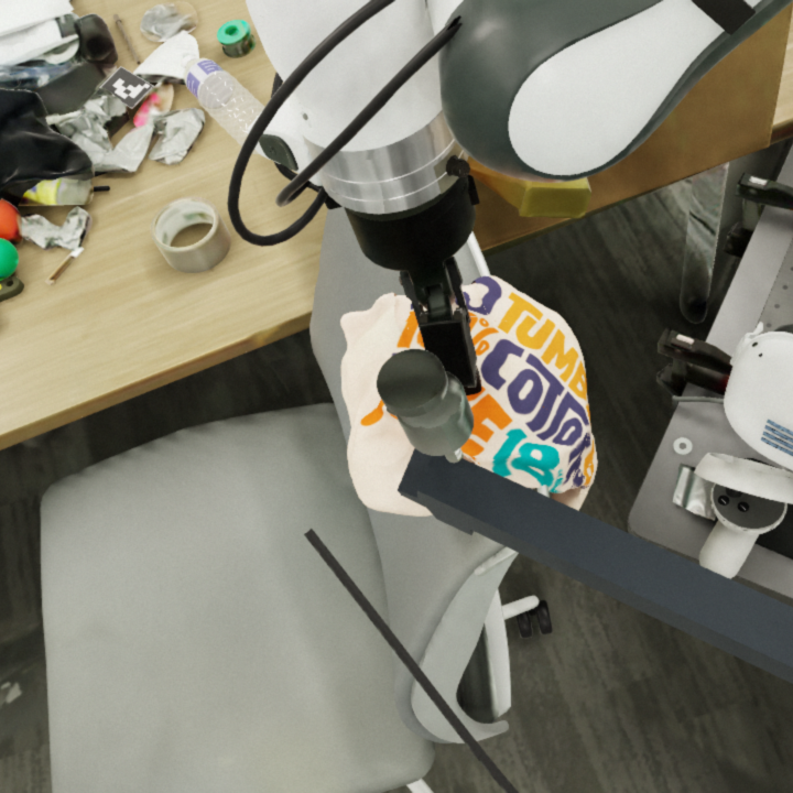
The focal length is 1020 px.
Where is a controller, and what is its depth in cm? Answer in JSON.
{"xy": [741, 520], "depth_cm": 89.7}
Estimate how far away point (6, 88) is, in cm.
143.3
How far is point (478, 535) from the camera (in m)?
0.732
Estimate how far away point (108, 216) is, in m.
1.347
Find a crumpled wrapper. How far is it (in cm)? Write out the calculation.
Location: (50, 231)
Endpoints: (22, 232), (91, 227)
Size in the image = sqrt((91 - 22)**2 + (232 - 227)**2) = 69 px
Actual size ~ 9.3 cm
Distance from the camera = focal length * actual size / size in the image = 1020 * 9.3 / 69 = 137.5 cm
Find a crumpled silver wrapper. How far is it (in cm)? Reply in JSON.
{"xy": [89, 134], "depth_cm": 138.7}
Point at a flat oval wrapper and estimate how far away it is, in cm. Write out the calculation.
Location: (185, 21)
Endpoints: (141, 30), (195, 11)
Size in the image = sqrt((195 - 141)**2 + (30 - 11)**2) = 57 px
Actual size ~ 8.5 cm
Distance from the camera = focal length * actual size / size in the image = 1020 * 8.5 / 57 = 152.1 cm
